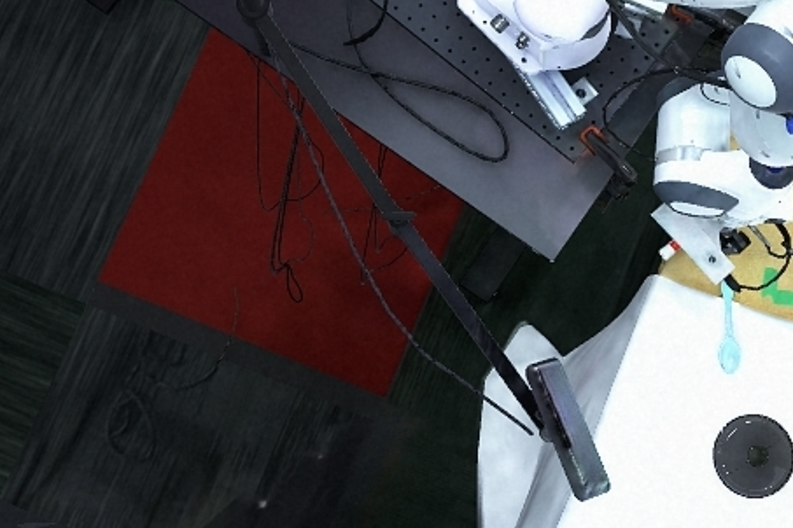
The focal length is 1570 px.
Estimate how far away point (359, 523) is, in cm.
300.4
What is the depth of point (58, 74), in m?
3.13
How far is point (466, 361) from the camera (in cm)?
307.1
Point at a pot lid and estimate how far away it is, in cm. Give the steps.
Position in the image: (748, 469)
Endpoints: (753, 414), (753, 498)
Apparent span = 498 - 414 = 84 px
Actual span ≈ 12.2 cm
Distance from the camera = focal length * actual span / apparent span = 1570 * 12.2 / 84 = 228.0 cm
